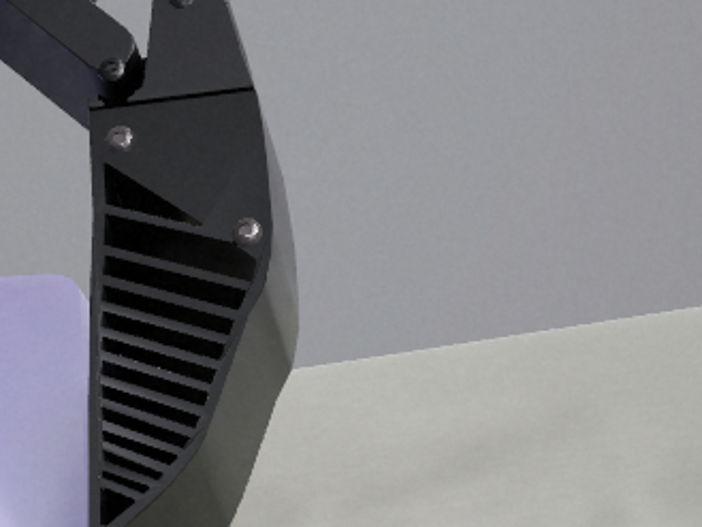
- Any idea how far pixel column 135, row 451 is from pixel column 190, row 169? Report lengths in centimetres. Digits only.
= 3.8
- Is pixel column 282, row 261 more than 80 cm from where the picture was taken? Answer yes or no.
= no
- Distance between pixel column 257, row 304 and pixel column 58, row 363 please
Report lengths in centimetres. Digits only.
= 4.3
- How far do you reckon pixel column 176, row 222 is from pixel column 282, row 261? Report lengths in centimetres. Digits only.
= 1.6
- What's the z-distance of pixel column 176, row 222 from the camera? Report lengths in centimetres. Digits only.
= 57.5
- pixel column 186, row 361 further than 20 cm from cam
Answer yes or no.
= yes
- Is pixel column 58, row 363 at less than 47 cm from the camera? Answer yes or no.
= no
